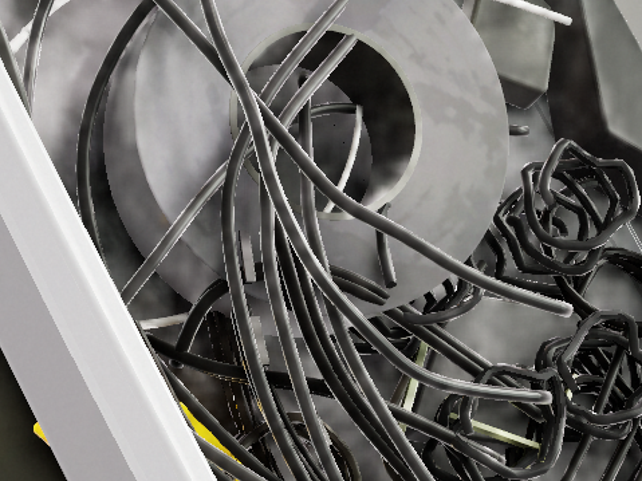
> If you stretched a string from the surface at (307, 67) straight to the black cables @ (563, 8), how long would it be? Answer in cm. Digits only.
14.3
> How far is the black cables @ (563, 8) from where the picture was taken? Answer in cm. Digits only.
97.5
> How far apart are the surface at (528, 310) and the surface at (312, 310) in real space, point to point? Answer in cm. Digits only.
13.5
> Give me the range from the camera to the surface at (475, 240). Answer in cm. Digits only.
85.3
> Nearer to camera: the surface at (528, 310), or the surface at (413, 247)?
surface at (413, 247)
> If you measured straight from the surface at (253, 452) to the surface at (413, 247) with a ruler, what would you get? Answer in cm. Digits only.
10.6
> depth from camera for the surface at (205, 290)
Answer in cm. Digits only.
81.9
